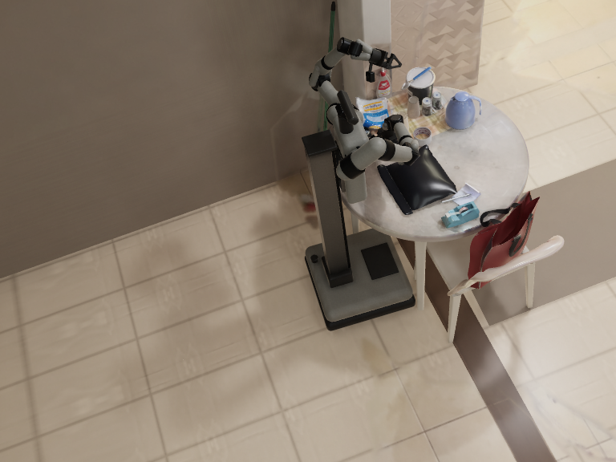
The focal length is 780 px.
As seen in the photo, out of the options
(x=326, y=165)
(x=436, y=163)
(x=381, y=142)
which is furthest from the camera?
(x=436, y=163)

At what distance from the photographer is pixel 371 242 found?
4.18 metres

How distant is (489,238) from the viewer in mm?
3381

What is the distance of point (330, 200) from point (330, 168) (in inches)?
8.57

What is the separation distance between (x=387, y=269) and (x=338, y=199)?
0.70 metres

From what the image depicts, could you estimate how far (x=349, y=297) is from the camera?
4.00 metres

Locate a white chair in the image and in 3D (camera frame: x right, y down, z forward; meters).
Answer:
(452,261), at (0.704, 0.146, 3.772)

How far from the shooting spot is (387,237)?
4198 millimetres

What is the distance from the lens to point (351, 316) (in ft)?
13.17

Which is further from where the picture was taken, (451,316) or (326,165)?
(451,316)

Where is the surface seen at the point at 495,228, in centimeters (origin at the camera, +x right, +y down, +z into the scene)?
(81.2, -1.2, 336.0)

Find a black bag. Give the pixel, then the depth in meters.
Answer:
[411, 186], 3.587 meters

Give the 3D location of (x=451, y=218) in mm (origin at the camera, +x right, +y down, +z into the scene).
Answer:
(640, -56, 3465)

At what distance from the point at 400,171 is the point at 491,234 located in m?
0.54

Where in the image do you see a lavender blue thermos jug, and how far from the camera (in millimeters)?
(458,117), 3760 millimeters

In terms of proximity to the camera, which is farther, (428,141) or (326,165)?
(428,141)

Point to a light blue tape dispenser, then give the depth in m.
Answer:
(465, 216), 3.474 m

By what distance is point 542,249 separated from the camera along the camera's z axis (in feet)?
10.87

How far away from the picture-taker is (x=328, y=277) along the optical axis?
13.094 ft

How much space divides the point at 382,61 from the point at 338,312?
4.389 feet

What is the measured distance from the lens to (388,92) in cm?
396.6
